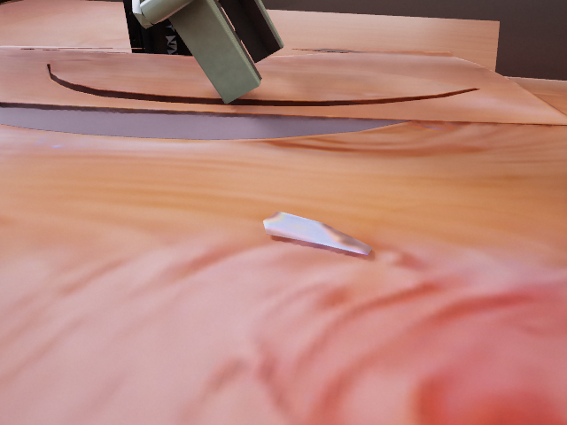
1. If you stretched a string from the surface at (x=414, y=119) straight to the orange sheet near (x=529, y=109), how long would it be? Report lengths in inches.
Approx. 2.8 inches.
2. Check: the surface at (x=414, y=119) nearer than 6.2 inches to camera?
No.
3. Estimate the true distance between the surface at (x=174, y=66) and the surface at (x=341, y=27). Report lengths in inches.
Approx. 75.4 inches.
4. checking depth order, the orange sheet near (x=529, y=109) or the surface at (x=353, y=42) nearer the camera?
The orange sheet near (x=529, y=109).
